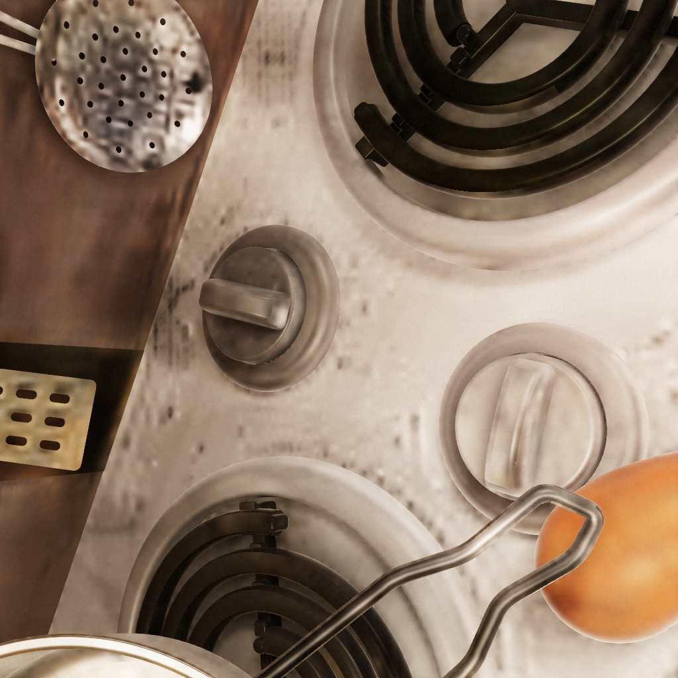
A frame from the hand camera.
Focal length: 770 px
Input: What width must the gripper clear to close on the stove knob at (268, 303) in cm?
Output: ~3.7 centimeters
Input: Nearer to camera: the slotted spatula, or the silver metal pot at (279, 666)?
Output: the silver metal pot
